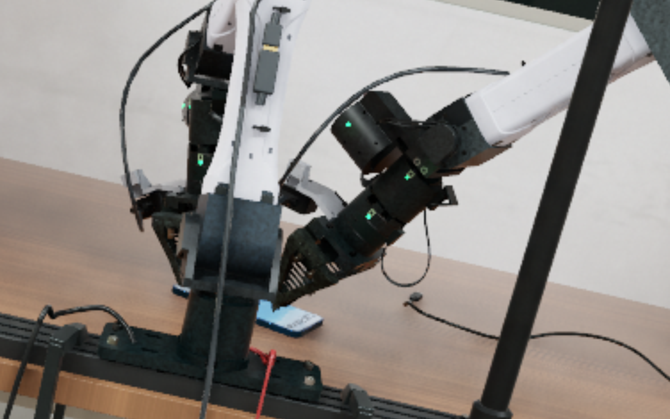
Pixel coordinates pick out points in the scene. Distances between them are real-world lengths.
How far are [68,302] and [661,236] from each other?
39.00 inches

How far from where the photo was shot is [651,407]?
141.6 centimetres

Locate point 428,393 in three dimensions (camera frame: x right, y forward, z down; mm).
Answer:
(93, 1273, 183)

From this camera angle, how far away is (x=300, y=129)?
1.850m

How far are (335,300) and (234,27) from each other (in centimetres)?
38.9

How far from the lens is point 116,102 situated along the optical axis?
5.997 feet

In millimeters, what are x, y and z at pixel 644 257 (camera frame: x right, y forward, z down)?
(457, 1917, 71)

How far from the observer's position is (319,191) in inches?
52.90

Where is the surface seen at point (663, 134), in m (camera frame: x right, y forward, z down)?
(0.475, 1.879, -0.109)

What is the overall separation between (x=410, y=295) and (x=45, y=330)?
0.607 metres

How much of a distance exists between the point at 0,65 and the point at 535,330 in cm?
84.2

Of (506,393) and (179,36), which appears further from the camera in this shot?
(179,36)

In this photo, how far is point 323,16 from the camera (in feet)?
5.962

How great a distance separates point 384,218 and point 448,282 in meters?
0.468

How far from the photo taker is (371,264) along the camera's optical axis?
53.86 inches

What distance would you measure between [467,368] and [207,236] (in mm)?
423

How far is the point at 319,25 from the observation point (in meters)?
1.820

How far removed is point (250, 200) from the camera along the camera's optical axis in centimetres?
109.4

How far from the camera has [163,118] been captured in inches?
72.29
